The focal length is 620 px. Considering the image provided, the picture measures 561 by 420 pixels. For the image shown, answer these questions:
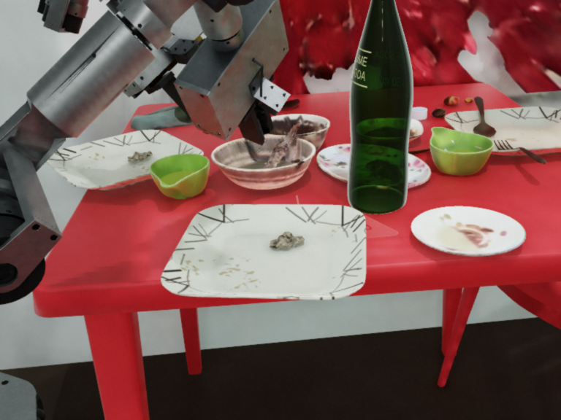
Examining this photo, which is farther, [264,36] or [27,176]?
[264,36]

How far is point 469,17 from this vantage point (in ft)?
4.322

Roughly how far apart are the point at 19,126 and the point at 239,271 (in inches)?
10.82

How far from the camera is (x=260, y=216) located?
76.5cm

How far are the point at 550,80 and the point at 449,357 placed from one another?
682mm

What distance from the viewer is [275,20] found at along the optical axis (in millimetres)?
671

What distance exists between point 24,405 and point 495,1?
121.6 cm

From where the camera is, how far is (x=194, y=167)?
915 mm

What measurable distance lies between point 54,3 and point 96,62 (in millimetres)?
541

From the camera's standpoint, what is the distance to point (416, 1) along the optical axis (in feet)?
4.208

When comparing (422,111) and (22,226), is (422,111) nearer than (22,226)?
No

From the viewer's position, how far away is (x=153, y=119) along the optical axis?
47.46 inches

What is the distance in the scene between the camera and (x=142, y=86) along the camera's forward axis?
0.732m

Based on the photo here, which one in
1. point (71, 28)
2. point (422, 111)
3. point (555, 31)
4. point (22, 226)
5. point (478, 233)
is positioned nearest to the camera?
point (22, 226)

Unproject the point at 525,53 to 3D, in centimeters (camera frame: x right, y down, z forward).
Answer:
(54.4, -34.8, 136.9)

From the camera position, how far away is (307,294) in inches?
24.12

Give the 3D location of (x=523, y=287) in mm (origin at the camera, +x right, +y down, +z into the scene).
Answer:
(467, 149, 1185)
